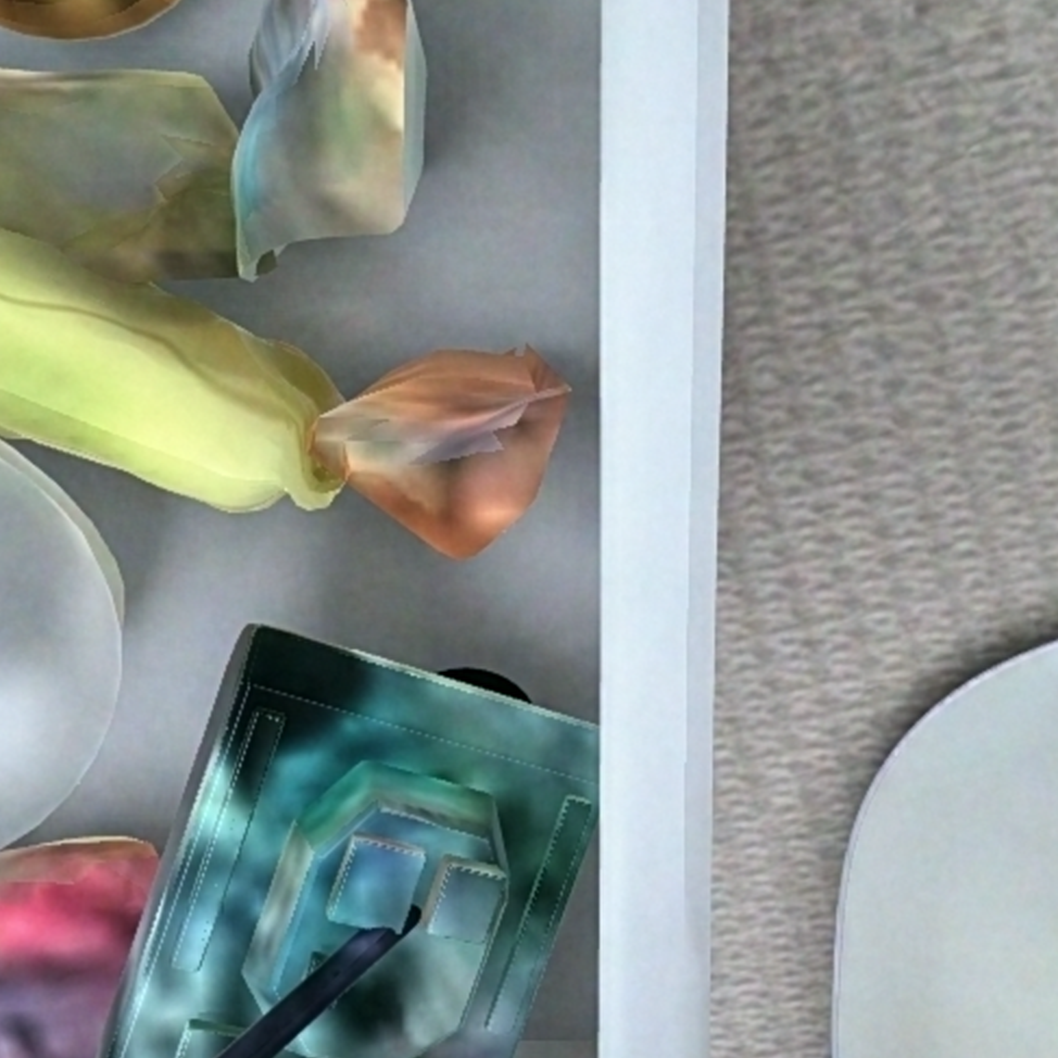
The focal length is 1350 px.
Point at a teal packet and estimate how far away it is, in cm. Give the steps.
Position in the image: (335, 1043)
Edges: (150, 892), (525, 1019)
Apparent size = sqrt((525 - 150)**2 + (1019 - 892)**2) = 396 px
Actual size ~ 3.4 cm
Distance = focal length * actual size / apparent size = 1350 * 3.4 / 396 = 11.6 cm
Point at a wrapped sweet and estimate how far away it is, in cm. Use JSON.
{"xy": [292, 155], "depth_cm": 9.2}
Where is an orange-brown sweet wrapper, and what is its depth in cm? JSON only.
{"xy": [483, 442], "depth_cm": 10.0}
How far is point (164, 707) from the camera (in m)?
0.140
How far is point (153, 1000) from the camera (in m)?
0.108
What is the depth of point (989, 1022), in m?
0.366
